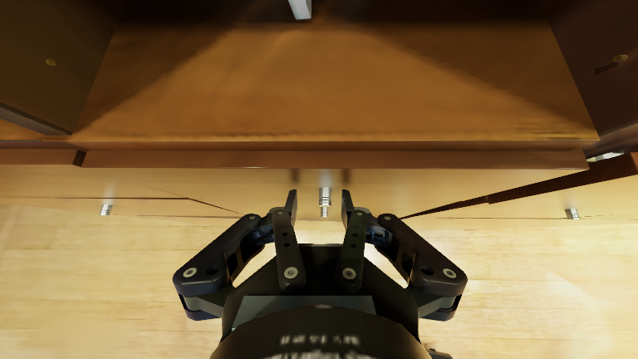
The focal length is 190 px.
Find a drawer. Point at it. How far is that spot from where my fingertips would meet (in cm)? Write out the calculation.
Where the fingertips would meet: at (319, 199), depth ≈ 18.6 cm
Drawer: at (378, 180), depth ≈ 15.9 cm
Forward = object depth - fingertip depth = 15.9 - 18.6 = -2.7 cm
Right of the fingertips ≈ 4.8 cm
Down from the fingertips ≈ -1.7 cm
Distance = √(forward² + right² + down²) = √((-2.7)² + 4.8² + (-1.7)²) = 5.8 cm
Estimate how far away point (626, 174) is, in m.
0.131
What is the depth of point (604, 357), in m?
0.959
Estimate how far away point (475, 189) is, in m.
0.186
